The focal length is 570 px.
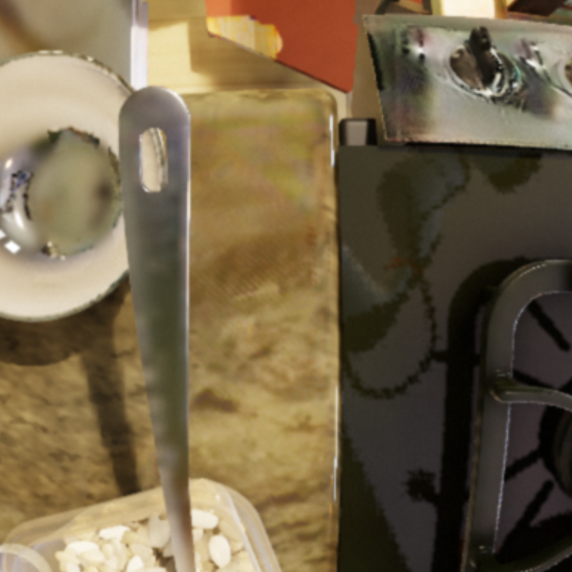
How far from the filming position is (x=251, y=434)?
301 mm

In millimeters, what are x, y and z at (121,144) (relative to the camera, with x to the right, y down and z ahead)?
(-51, -44, 167)

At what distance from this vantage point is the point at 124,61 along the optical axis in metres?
1.028

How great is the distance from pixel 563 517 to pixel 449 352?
14.1 cm

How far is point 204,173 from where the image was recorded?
0.292 metres

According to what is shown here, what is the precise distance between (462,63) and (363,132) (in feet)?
0.246

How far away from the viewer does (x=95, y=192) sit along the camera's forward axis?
0.288 metres

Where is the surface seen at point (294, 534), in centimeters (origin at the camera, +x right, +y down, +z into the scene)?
(0.7, 14.2, 30.5)

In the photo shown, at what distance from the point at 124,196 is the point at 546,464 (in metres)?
0.283

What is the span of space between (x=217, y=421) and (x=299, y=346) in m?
0.060

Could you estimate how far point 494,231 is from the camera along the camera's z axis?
0.298 meters

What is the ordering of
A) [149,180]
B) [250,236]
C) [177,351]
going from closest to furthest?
1. [177,351]
2. [149,180]
3. [250,236]

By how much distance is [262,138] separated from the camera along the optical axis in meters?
0.292

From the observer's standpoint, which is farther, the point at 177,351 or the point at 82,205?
the point at 82,205

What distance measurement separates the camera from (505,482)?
30.7cm

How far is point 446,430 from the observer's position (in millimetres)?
303

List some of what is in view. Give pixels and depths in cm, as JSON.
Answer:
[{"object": "slotted metal spoon", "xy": [161, 320], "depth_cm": 18.7}, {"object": "bowl", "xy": [9, 201], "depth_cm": 28.2}, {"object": "stove grate", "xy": [491, 446], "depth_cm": 27.2}]

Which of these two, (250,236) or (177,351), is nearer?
(177,351)
